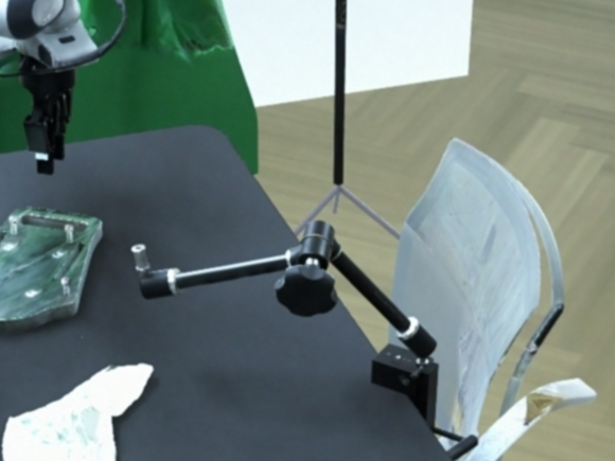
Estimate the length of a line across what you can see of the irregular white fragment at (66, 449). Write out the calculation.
Physical span ≈ 13.7 cm
Edges: (3, 439), (115, 458)
Span in pixels = √((115 − 3)² + (458 − 439)²) = 114 px
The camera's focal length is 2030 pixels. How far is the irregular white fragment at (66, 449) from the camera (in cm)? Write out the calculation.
Distance = focal length × physical span ÷ span in pixels = 2030 × 13.7 ÷ 114 = 244.0 cm
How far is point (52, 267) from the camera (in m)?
2.69
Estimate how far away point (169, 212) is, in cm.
285.1
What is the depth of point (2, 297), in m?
2.62
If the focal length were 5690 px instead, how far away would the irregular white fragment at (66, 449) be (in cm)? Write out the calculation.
Distance = focal length × physical span ÷ span in pixels = 5690 × 13.7 ÷ 114 = 683.8 cm
